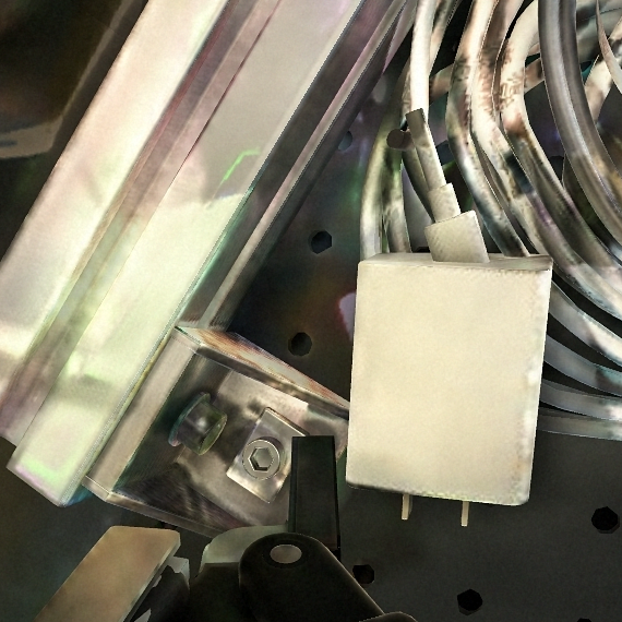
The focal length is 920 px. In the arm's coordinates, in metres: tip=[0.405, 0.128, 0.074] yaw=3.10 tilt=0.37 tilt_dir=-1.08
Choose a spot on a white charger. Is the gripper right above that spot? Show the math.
White charger: pixel (423, 434)
Going straight down, the gripper lands at: (484, 464)
Offset right in the picture: about -0.012 m
Offset up in the picture: about 0.005 m
Picture right, in the arm's axes = (cos(yaw), sin(yaw)) = (cos(3.10), sin(3.10)) = (-0.999, 0.042)
Picture up, in the arm's axes = (-sin(yaw), cos(yaw)) = (-0.042, -0.999)
Move = offset right * picture right + offset up * picture up = -0.012 * (-0.999, 0.042) + 0.005 * (-0.042, -0.999) = (0.012, -0.005) m
Target = tip + move = (0.405, 0.128) + (0.012, -0.005) = (0.417, 0.123) m
Distance to move = sqrt(0.012^2 + (-0.005)^2) = 0.013 m
Lined up (within 0.02 m)? 0.013 < 0.02, so yes
